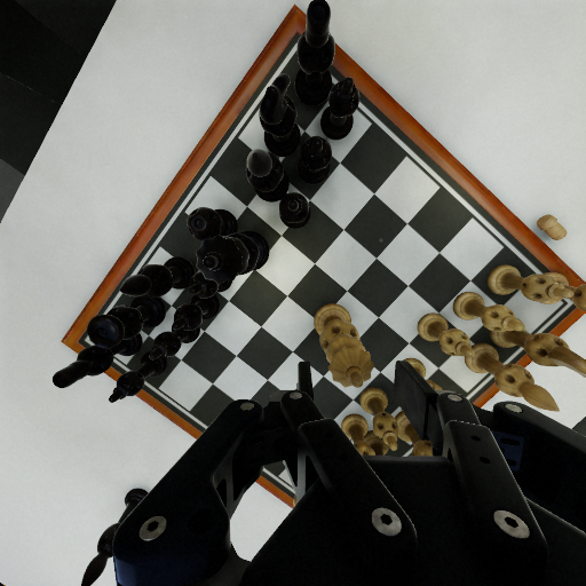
how much to move the arm left or right and up or down so it lines up with the tan bishop at 512,382
Report lengths in cm. -> Right: 13.7 cm, then down: 3.4 cm.
from the fingertips, is pixel 85,488 under 20 cm away
True or false? -> False.
Say whether the arm needs to shift left or right to align with pixel 551,169. -> Right.
To get the tool pointing straight at pixel 84,381, which way do I go and by how much? Report lengths in cm. -> Left: 26.0 cm, then down: 7.5 cm.
